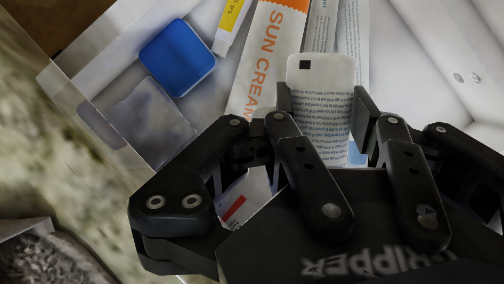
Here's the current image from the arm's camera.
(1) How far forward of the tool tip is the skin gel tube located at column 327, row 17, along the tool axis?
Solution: 7.6 centimetres.
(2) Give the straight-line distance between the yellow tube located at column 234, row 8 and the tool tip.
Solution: 10.3 centimetres.
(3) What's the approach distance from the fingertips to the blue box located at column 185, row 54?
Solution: 6.1 centimetres.
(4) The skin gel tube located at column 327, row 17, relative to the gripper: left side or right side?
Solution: Right.
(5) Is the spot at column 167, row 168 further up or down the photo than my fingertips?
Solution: Down.
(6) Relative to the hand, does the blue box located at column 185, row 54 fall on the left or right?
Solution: Left.
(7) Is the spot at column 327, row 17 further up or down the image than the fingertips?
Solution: Up.
